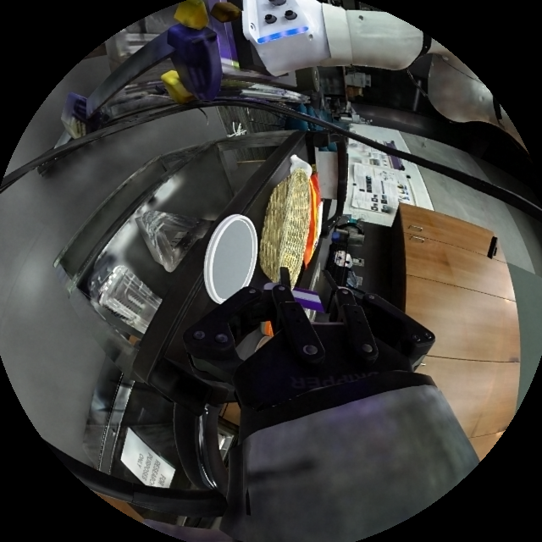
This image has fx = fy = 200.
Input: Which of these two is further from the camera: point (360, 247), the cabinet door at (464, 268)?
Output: point (360, 247)
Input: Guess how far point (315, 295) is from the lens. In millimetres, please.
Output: 460 millimetres
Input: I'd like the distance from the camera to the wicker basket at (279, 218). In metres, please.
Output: 0.284 metres
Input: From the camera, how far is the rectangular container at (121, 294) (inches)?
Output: 12.6 inches
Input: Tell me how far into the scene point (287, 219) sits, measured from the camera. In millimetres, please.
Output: 270 millimetres
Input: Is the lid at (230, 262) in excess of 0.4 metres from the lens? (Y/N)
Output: N
